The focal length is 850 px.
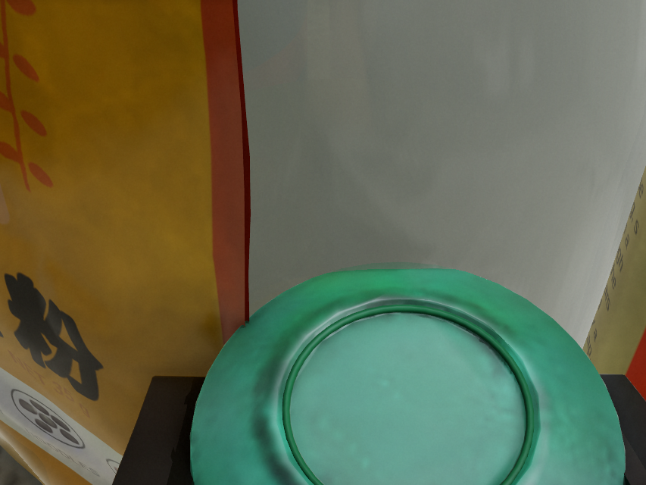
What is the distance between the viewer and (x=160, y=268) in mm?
93

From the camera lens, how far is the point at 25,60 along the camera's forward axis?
0.089m

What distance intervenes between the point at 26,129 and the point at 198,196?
27mm

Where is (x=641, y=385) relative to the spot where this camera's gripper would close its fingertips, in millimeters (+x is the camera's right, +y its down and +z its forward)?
(38, -4, 18)

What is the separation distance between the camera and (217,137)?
75mm

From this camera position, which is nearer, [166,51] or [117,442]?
[166,51]

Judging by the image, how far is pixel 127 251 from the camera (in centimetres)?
9.5

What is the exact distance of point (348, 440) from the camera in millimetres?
76

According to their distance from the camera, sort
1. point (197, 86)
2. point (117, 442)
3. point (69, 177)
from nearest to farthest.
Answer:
point (197, 86), point (69, 177), point (117, 442)

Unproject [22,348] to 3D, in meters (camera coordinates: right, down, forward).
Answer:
(-0.045, 0.016, 0.127)

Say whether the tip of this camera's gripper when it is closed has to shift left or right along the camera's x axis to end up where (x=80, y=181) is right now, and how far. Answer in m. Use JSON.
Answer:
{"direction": "left", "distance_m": 0.034}

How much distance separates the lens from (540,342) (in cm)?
8.4

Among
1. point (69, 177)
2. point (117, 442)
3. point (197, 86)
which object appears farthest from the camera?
point (117, 442)

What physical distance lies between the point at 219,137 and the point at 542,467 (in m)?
0.040

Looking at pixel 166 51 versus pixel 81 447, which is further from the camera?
pixel 81 447

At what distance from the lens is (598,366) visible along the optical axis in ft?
0.442

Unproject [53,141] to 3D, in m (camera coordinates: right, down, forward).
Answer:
(-0.030, -0.011, 0.093)

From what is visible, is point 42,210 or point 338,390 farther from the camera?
point 42,210

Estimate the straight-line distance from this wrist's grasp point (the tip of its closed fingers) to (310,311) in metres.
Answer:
0.027

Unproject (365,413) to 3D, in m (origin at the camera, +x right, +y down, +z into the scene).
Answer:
(0.004, 0.016, 0.078)

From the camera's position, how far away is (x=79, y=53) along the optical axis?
0.083 meters

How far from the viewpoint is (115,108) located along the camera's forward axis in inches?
3.25

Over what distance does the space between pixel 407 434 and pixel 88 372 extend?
0.186 feet

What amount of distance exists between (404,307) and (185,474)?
27 mm

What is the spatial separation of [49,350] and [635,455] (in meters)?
0.079

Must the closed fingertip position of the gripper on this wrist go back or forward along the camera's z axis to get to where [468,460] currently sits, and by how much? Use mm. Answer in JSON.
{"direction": "back", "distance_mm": 28}
